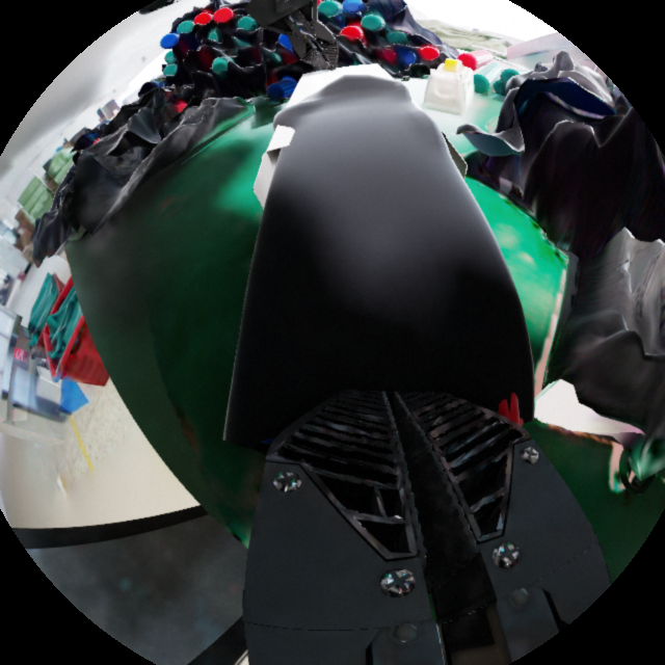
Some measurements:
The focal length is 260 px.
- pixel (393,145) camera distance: 123 mm
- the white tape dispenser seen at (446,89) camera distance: 187 mm
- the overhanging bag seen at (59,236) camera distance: 329 mm
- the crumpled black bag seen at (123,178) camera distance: 296 mm
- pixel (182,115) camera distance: 279 mm
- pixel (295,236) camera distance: 105 mm
